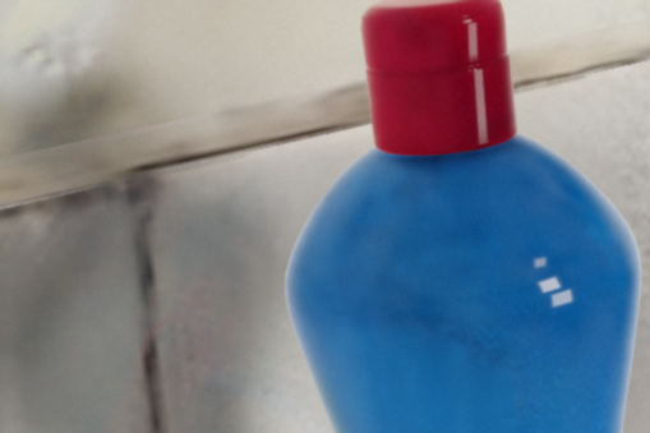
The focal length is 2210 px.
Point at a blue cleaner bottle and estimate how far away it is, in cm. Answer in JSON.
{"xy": [432, 279], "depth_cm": 39.8}
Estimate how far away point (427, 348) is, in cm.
40.0
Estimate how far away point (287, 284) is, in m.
0.424
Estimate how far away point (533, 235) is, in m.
0.403
